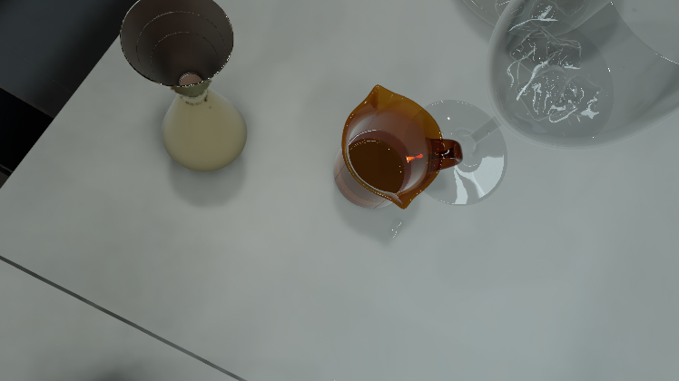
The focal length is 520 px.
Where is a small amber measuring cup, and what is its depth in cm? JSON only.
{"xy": [371, 160], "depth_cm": 32.9}
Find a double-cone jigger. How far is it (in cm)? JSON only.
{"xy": [169, 37], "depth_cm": 23.5}
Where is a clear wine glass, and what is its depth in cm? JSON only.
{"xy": [582, 36], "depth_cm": 17.3}
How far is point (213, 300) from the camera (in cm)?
30.8
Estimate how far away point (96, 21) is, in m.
0.725
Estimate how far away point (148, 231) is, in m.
0.309
